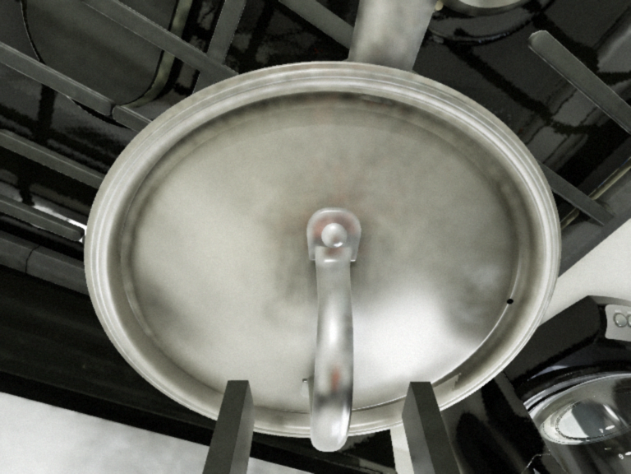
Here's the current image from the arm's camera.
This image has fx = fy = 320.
Depth-wise, the spot at pixel 131,439 or the stove grate near 154,34: which comes first?
the stove grate near 154,34
If you measured straight from the steel saucepan lid near 344,281 to the spot at pixel 507,239 with a ruler, what would you get, in centimetres?
7 cm
Compute the norm of the vector from the stove grate near 154,34 to the spot at pixel 351,76. Measure in centimetres.
14 cm
How far does the camera sit from the spot at pixel 96,391, in centimetres?
24 cm
i need the depth for the steel saucepan lid near 344,281
Measure in centimetres.
11 cm
How far are the spot at pixel 132,413 and the spot at pixel 394,419 from each other, in centimetres?
18 cm
